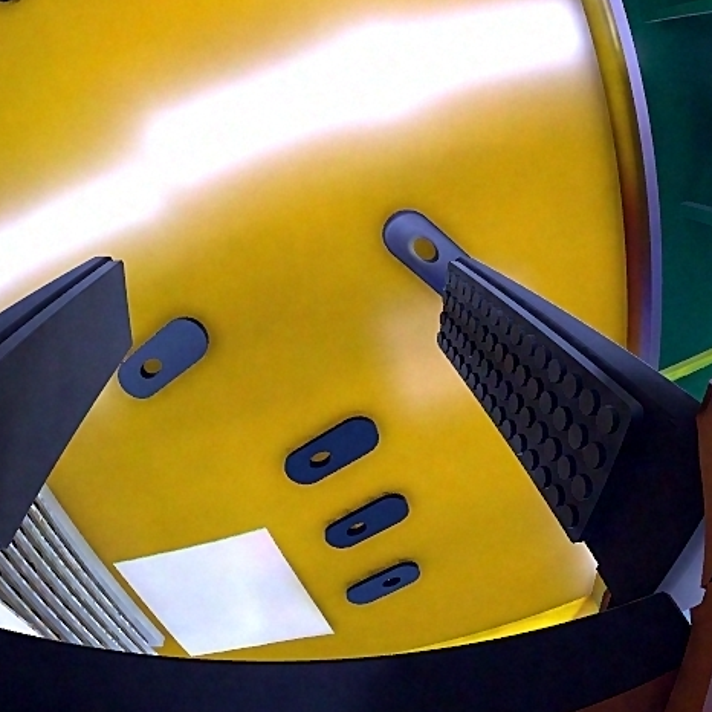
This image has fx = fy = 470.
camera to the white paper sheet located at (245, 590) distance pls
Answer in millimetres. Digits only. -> 299
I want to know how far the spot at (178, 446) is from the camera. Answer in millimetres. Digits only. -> 244
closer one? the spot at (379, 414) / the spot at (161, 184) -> spot at (161, 184)
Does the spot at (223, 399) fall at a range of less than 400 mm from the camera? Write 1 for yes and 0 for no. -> 1
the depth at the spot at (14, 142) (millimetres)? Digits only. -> 166
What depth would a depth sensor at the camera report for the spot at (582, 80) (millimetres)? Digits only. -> 183
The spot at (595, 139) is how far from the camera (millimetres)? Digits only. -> 196
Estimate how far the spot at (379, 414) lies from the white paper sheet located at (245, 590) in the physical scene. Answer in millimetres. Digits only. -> 172
